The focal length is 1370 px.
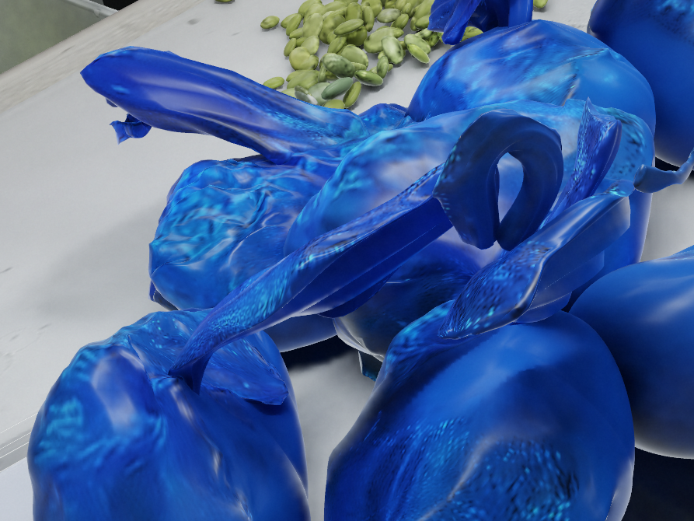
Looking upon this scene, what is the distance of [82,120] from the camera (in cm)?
109.8

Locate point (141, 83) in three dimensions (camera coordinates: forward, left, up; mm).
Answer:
(796, 119, 103)

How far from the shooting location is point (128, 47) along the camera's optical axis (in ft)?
2.646

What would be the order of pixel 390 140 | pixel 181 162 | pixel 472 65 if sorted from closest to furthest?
pixel 390 140 → pixel 472 65 → pixel 181 162

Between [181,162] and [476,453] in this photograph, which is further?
[181,162]

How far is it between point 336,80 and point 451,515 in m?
0.540

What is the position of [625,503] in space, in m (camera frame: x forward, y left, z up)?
(0.544, -0.110, -0.096)

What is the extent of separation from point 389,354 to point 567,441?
136 mm

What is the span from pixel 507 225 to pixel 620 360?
4.56 inches

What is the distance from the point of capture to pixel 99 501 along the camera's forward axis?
0.590 meters

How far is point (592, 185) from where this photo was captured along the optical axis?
1.774 ft

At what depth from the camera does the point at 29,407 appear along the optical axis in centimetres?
78.8

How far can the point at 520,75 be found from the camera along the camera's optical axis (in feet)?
2.438

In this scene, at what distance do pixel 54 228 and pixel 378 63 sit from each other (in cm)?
27.4

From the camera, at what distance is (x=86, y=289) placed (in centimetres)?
88.3

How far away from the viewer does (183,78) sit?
0.793 meters

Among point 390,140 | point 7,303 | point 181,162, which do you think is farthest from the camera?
point 181,162

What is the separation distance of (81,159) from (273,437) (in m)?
0.479

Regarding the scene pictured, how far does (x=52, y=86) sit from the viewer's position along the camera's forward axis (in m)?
1.168

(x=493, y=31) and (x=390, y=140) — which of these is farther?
(x=493, y=31)

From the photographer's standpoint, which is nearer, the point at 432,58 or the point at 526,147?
the point at 526,147

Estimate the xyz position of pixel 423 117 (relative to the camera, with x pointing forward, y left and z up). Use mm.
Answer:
(766, -43, 80)

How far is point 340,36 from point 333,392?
42.2cm
